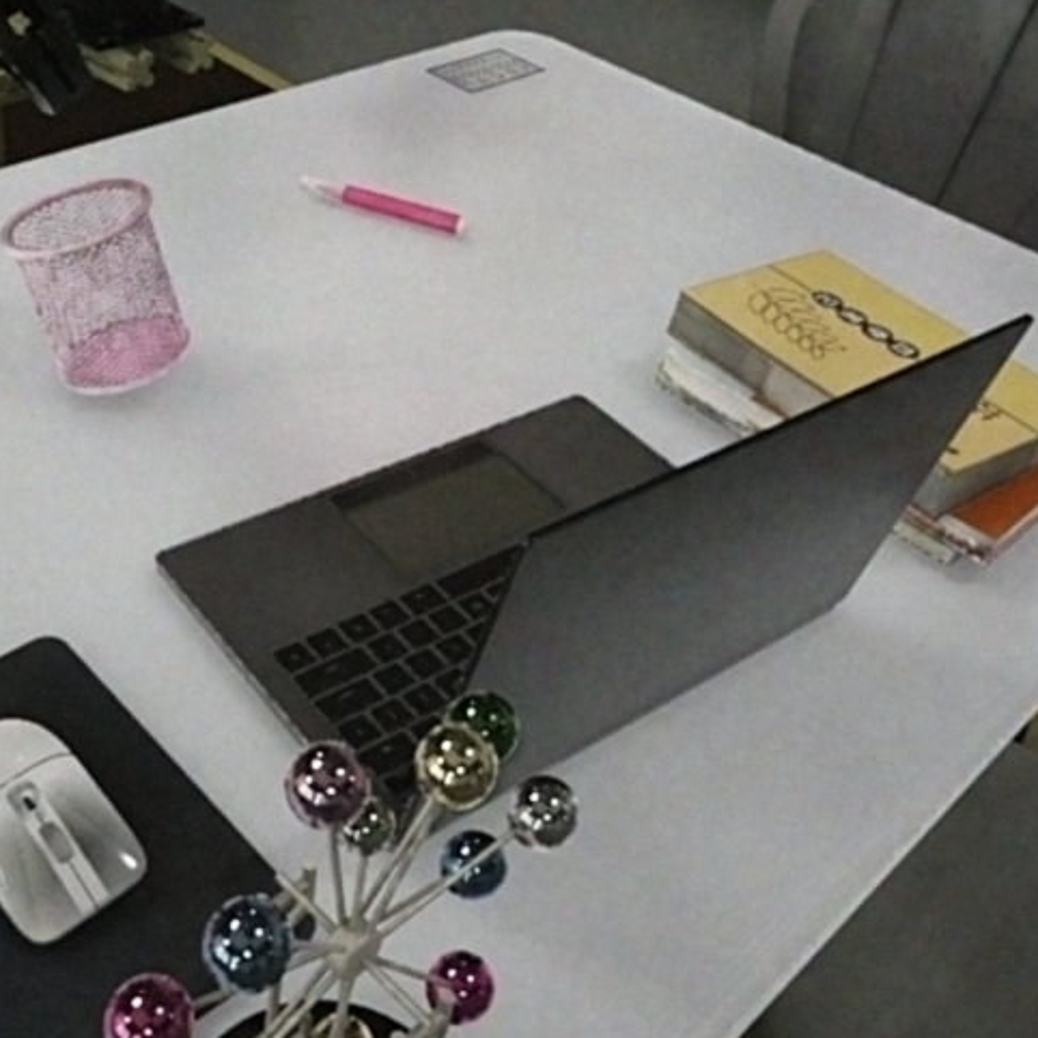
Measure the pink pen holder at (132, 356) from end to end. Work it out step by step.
True size ≈ 12.5 cm
Edges: (65, 187), (132, 387)
Size in pixels = √((132 − 65)² + (387 − 187)²) = 211 px
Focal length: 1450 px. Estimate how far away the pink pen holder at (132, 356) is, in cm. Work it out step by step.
Depth = focal length × true size / size in pixels = 1450 × 12.5 / 211 = 85.9 cm
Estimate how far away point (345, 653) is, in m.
0.681
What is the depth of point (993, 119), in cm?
154.0
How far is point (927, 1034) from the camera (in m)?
0.879
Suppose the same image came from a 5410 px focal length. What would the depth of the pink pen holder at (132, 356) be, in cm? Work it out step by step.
Depth = focal length × true size / size in pixels = 5410 × 12.5 / 211 = 320.5 cm
